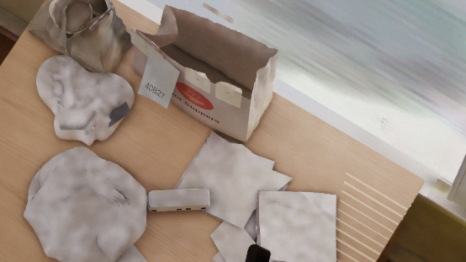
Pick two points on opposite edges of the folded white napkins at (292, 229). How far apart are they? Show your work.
Real span: about 16.7 cm
Edge pixels: (255, 228), (335, 231)
Apparent span = sqrt((335 - 255)^2 + (231 - 228)^2) = 80 px
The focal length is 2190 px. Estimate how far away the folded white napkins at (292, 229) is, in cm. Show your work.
Depth = focal length * real span / apparent span = 2190 * 16.7 / 80 = 457.2 cm
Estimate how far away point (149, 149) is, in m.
4.64
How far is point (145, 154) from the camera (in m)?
4.64
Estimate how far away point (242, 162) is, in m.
4.61
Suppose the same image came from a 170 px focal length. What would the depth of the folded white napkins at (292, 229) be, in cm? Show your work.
Depth = focal length * real span / apparent span = 170 * 16.7 / 80 = 35.5 cm
